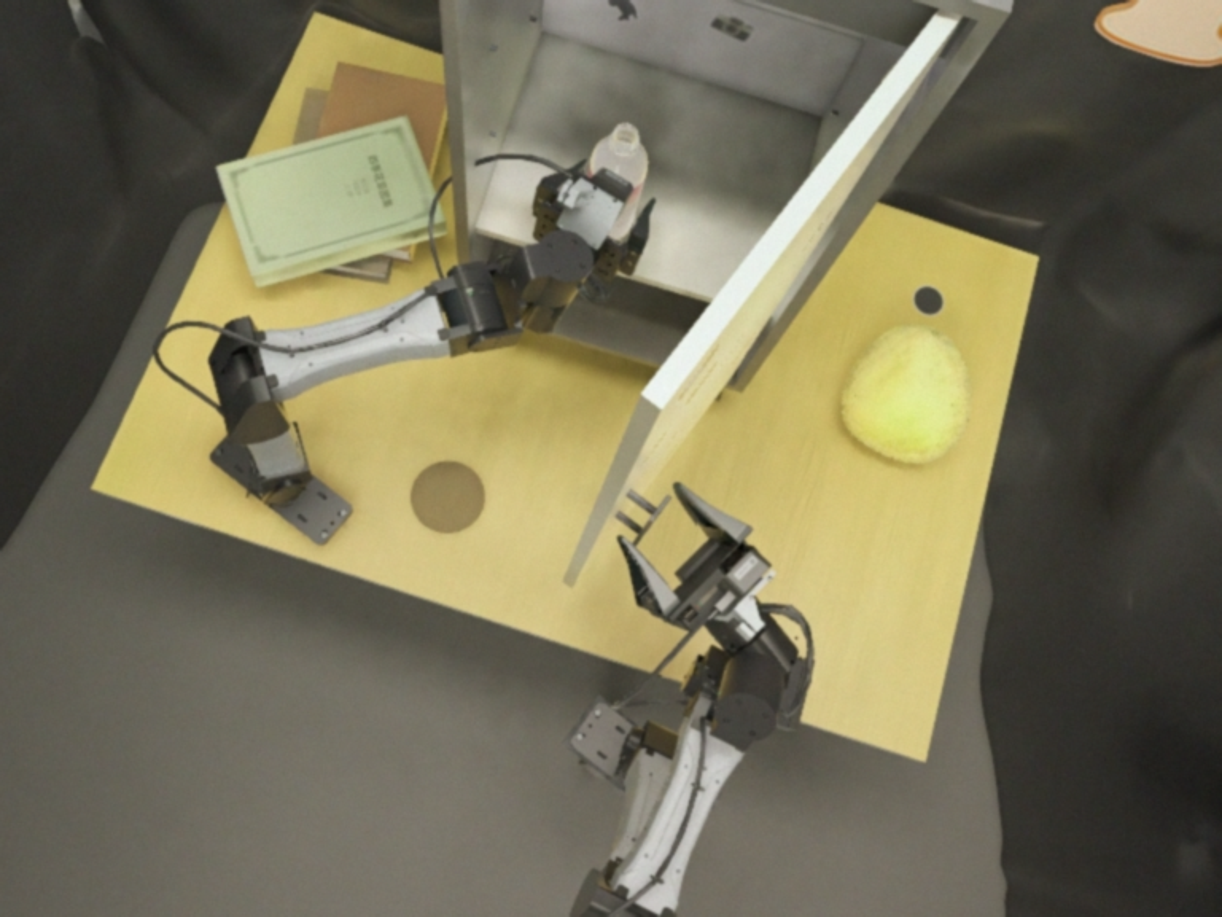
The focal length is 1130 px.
the green book at (x=319, y=217) real width (meters)	0.18
the green book at (x=319, y=217) camera range (meters)	1.52
the green book at (x=319, y=217) measured length (meters)	0.27
the coaster at (x=457, y=491) real width (meters)	0.10
the yellow plush at (x=890, y=378) depth value (meters)	1.56
the yellow plush at (x=890, y=378) width (real) (meters)	0.18
